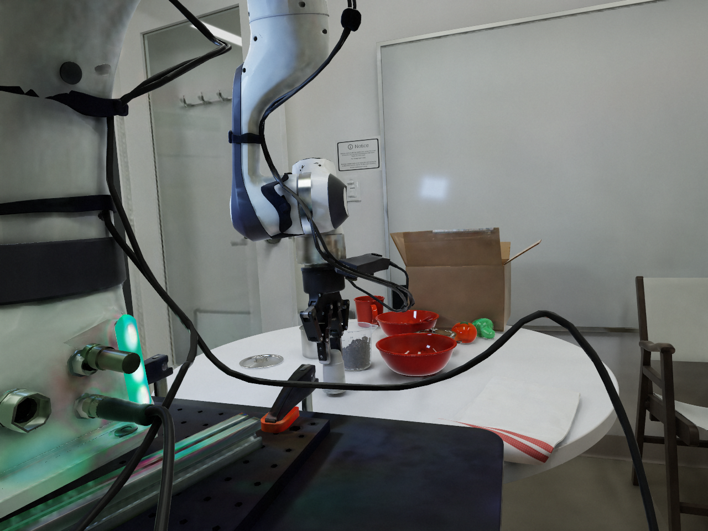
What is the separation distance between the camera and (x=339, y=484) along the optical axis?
1.182 feet

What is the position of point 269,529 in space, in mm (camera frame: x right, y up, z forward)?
(-56, -176, 312)

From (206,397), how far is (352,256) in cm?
138.1

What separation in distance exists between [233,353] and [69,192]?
887 mm

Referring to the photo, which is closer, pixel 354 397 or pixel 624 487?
pixel 354 397

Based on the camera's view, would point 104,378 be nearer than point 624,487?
Yes

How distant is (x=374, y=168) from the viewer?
6.916ft

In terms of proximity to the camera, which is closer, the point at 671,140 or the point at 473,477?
the point at 473,477

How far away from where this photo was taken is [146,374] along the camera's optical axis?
546 millimetres

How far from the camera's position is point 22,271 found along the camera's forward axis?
11.28 inches

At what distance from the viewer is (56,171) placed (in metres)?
0.301

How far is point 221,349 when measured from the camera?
1191 mm

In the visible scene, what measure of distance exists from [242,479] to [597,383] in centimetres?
70.3

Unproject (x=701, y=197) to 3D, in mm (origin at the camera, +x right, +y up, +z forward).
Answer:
(1289, 253, 1734)

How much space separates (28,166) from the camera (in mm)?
291

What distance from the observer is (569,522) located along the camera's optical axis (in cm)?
156.0

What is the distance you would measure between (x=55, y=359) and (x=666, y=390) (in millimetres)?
1561
